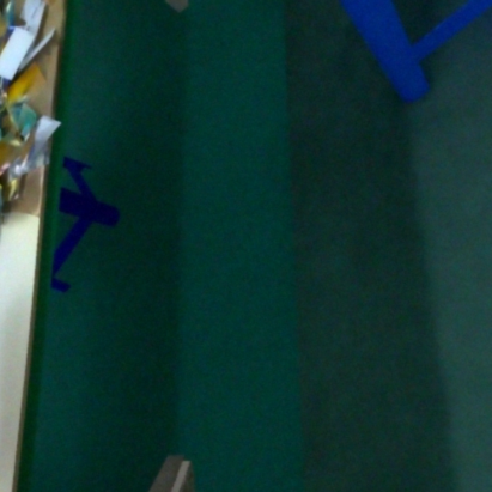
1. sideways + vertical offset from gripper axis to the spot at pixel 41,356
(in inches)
Left 8.9 inches and down 3.8 inches
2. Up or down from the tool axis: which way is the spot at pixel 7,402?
Down
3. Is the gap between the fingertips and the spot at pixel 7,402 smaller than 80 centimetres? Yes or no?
Yes
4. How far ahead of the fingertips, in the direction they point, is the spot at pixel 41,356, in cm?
25.4 centimetres
